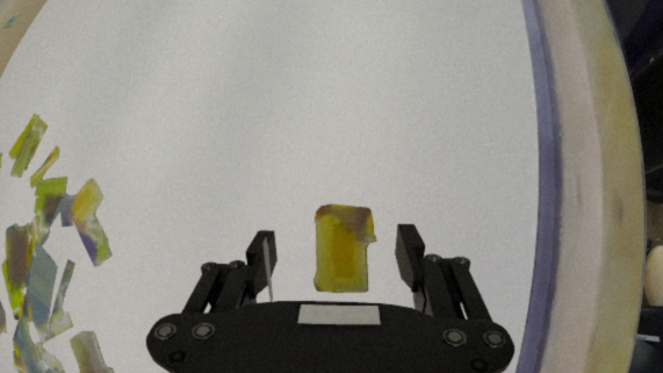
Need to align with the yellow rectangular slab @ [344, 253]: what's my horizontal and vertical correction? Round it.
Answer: 0 cm to the right / 1 cm down
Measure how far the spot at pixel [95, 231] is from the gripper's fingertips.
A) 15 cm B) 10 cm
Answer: A
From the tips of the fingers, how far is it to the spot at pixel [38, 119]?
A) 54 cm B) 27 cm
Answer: B
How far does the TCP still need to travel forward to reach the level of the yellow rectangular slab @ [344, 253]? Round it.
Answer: 1 cm
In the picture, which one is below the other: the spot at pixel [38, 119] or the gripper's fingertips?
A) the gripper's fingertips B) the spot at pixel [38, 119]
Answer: A
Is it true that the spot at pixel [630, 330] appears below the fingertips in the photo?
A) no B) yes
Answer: B
